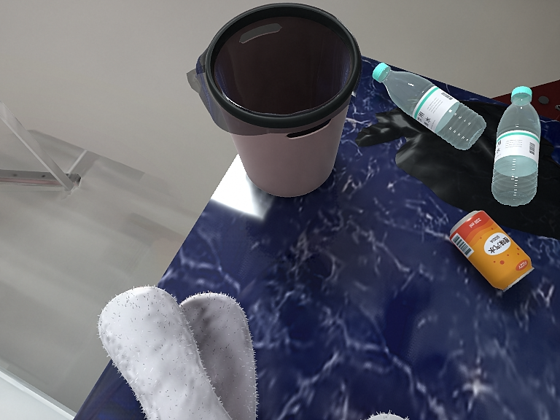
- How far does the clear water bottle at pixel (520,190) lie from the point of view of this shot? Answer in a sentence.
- The clear water bottle at pixel (520,190) lies at roughly 74.0 cm from the camera.
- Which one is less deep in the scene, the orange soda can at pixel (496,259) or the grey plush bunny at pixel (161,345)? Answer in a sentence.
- Between the orange soda can at pixel (496,259) and the grey plush bunny at pixel (161,345), the one that comes first in depth is the grey plush bunny.
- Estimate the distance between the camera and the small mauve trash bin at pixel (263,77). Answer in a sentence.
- The z-distance from the camera to the small mauve trash bin at pixel (263,77) is 76.9 cm.
